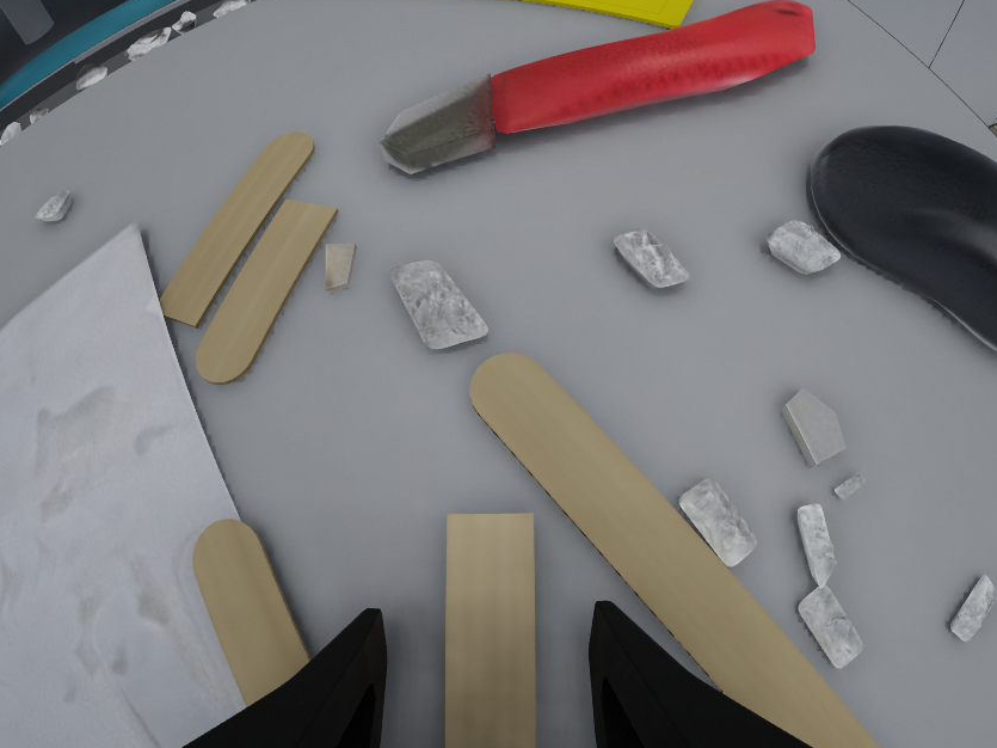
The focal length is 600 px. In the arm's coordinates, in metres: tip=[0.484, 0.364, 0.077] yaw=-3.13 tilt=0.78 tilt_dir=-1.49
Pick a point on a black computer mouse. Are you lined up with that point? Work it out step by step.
Black computer mouse: pixel (873, 206)
Spot straight below the gripper: (490, 631)
Offset right in the image ≈ 0.108 m
Offset up in the image ≈ 0.105 m
Image right, in the arm's axes = (cos(yaw), sin(yaw)) = (cos(-3.13), sin(-3.13)) = (-1.000, -0.012)
Image up, in the arm's axes = (-sin(yaw), cos(yaw)) = (0.012, -1.000)
Move = offset right · image right + offset up · image up = 0.108 · (-1.000, -0.012) + 0.105 · (0.012, -1.000) = (-0.107, -0.106) m
Goal = tip + move = (0.484, 0.364) + (-0.107, -0.106) = (0.377, 0.258) m
Length of the move = √((-0.107)² + (-0.106)²) = 0.151 m
Lined up (within 0.02 m)? 0.151 ≥ 0.02, so no
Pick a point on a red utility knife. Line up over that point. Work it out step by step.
Red utility knife: pixel (728, 65)
Spot straight below the gripper: (490, 631)
Offset right in the image ≈ 0.080 m
Offset up in the image ≈ 0.170 m
Image right, in the arm's axes = (cos(yaw), sin(yaw)) = (cos(-3.13), sin(-3.13)) = (-1.000, -0.012)
Image up, in the arm's axes = (-sin(yaw), cos(yaw)) = (0.012, -1.000)
Move = offset right · image right + offset up · image up = 0.080 · (-1.000, -0.012) + 0.170 · (0.012, -1.000) = (-0.078, -0.171) m
Goal = tip + move = (0.484, 0.364) + (-0.078, -0.171) = (0.406, 0.193) m
Length of the move = √((-0.078)² + (-0.171)²) = 0.188 m
Lined up before moving (within 0.02 m)? 0.188 ≥ 0.02, so no
